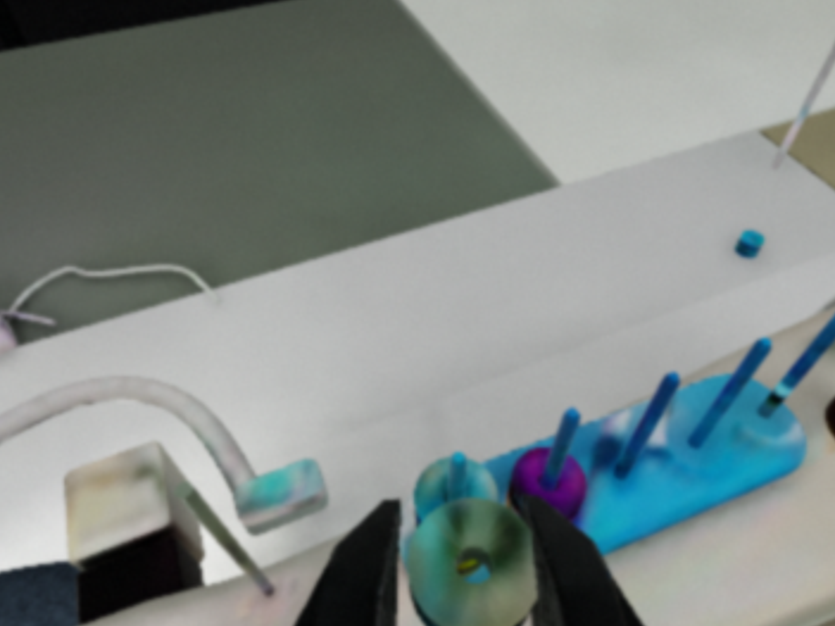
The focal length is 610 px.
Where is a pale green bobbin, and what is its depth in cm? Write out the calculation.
Pixel: (510, 581)
Endpoints: (409, 580), (534, 567)
Apparent size = sqrt((534 - 409)**2 + (580 - 567)**2) = 126 px
Actual size ~ 1.9 cm
Depth = focal length * actual size / apparent size = 610 * 1.9 / 126 = 9.2 cm
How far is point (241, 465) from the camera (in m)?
0.21
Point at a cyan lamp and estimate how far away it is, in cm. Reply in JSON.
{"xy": [291, 481], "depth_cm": 20.8}
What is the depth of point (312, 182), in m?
0.64
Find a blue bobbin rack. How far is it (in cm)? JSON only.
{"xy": [629, 496], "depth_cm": 18.2}
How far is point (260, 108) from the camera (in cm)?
72.9
